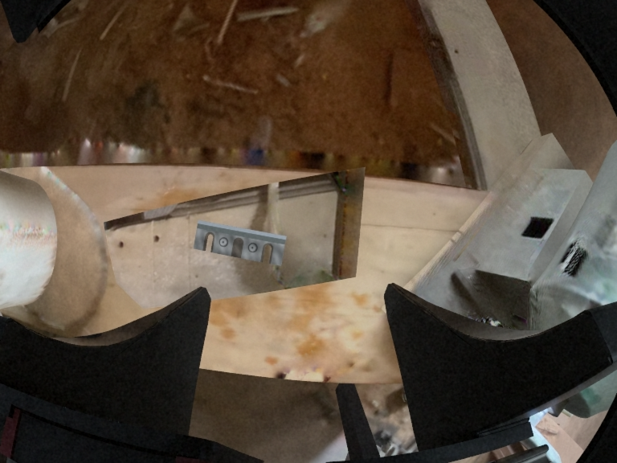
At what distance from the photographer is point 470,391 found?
2.76 inches

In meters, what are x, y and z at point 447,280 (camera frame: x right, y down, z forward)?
(0.137, 0.048, 0.288)

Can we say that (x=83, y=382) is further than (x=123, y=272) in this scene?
No

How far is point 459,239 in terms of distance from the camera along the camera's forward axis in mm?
308

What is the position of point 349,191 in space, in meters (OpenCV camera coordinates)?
(0.039, -0.037, 0.293)

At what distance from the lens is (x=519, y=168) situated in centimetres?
30.7

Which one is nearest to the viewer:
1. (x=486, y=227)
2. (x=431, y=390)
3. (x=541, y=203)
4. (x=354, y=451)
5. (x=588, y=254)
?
(x=431, y=390)

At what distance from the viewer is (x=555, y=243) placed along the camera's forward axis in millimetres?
207

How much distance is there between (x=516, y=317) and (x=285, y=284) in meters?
0.218

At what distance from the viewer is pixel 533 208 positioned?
246 millimetres

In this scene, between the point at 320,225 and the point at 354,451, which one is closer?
the point at 320,225

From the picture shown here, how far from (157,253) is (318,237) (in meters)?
0.160

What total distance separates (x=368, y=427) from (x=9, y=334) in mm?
908

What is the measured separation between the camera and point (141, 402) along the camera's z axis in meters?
0.076

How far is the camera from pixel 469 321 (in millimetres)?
88

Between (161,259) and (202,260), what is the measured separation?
1.77 inches

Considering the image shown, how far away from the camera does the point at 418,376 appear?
0.106 m
